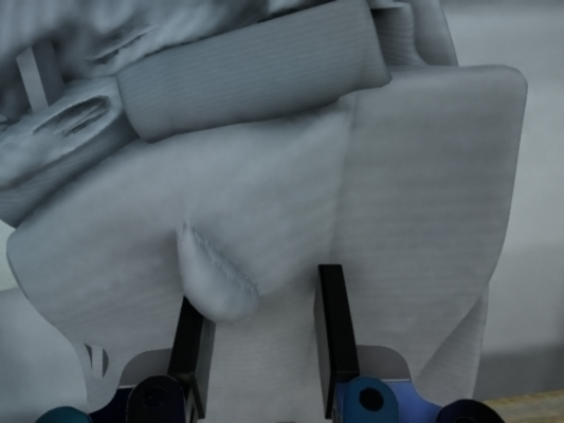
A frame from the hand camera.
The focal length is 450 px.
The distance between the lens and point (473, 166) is 11.3 cm.
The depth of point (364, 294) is 14.7 cm.
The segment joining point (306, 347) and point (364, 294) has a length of 5.0 cm.
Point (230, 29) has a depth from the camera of 12.1 cm.
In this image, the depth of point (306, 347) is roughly 18.4 cm.
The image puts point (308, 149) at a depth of 11.7 cm.
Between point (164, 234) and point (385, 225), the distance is 6.1 cm.
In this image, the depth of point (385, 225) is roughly 13.0 cm.
